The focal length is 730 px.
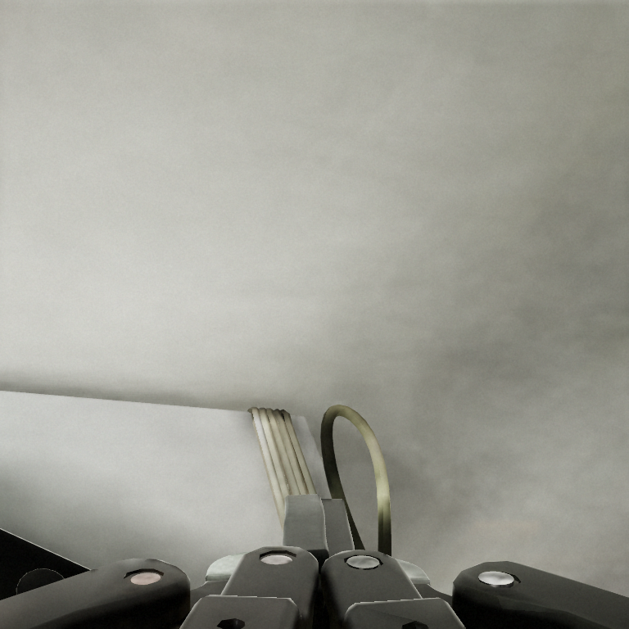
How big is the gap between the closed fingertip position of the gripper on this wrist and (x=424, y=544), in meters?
0.165

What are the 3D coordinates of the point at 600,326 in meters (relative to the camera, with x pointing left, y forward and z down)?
(-0.097, 0.247, 0.004)

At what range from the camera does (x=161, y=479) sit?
166mm

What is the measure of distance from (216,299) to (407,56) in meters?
0.073

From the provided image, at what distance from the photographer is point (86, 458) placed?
0.535 feet

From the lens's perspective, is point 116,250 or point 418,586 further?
point 116,250

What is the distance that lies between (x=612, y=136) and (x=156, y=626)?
167 millimetres

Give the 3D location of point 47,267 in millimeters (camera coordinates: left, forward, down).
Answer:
(59, 160, -10)

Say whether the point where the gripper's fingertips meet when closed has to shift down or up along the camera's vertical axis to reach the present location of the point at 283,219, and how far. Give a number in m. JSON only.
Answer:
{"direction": "up", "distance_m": 0.070}

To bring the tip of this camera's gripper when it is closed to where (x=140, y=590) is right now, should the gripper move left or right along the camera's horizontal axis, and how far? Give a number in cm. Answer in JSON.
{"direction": "left", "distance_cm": 2.3}

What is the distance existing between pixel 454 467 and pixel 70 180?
0.180m

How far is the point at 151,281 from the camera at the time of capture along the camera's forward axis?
0.172 metres

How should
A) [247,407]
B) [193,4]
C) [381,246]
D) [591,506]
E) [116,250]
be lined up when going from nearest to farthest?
[193,4], [116,250], [381,246], [247,407], [591,506]

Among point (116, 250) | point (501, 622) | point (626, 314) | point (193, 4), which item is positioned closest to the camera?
point (501, 622)

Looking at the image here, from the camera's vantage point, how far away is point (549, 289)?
0.225m

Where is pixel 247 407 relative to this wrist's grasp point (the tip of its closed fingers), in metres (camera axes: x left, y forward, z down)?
(0.020, 0.062, -0.020)

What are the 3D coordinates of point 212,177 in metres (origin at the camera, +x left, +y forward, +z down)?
(0.022, 0.160, -0.030)

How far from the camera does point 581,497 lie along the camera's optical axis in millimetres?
324

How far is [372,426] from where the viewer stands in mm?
238

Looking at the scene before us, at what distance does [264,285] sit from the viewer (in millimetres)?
185

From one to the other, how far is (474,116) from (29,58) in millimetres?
100

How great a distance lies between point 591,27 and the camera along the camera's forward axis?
17.0 cm

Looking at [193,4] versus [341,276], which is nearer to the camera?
[193,4]

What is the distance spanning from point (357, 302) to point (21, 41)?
0.105 metres

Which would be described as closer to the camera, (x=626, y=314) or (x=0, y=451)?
(x=0, y=451)

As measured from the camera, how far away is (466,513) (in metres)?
0.297

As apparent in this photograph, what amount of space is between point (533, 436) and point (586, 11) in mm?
161
